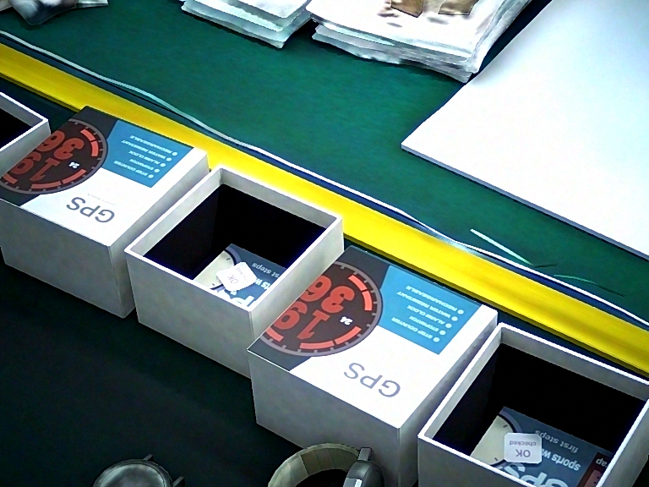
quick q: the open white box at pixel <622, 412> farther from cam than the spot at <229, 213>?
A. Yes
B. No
B. No
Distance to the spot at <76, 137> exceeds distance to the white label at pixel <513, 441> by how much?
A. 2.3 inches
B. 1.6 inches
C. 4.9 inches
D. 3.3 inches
C. 4.9 inches
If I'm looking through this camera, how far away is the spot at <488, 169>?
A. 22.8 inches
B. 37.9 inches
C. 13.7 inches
B. 37.9 inches
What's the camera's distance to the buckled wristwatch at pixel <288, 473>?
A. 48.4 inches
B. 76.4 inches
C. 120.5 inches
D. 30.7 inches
D. 30.7 inches
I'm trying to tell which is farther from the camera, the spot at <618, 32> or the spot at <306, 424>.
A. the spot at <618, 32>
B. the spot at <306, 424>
A. the spot at <618, 32>
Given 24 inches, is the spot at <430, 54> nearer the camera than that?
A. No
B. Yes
A. No
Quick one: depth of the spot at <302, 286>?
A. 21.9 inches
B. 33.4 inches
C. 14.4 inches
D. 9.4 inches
B. 33.4 inches
